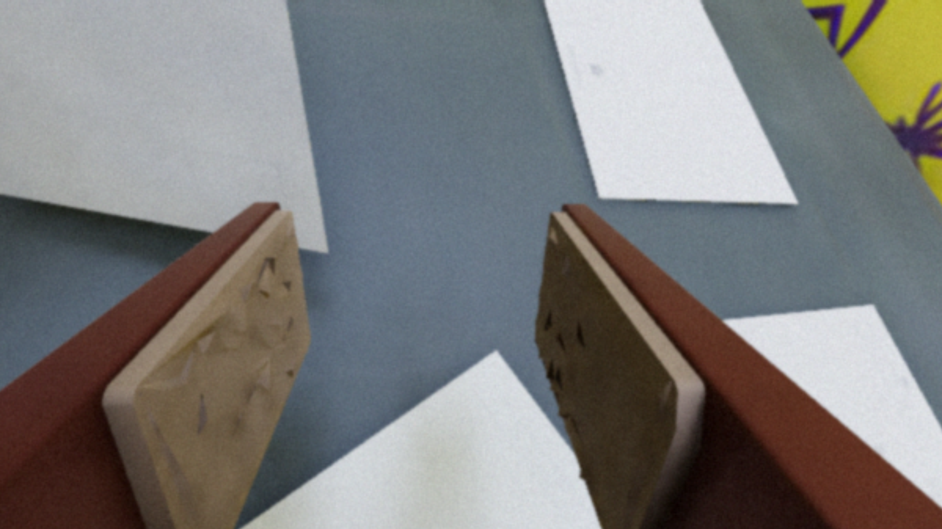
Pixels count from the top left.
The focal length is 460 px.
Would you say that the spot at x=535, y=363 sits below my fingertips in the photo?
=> Yes
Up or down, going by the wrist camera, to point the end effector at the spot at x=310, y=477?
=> Down
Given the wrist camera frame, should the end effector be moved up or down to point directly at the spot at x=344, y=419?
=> Down
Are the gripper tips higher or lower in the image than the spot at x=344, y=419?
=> Higher
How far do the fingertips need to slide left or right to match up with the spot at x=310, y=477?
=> 1.3 inches to the left
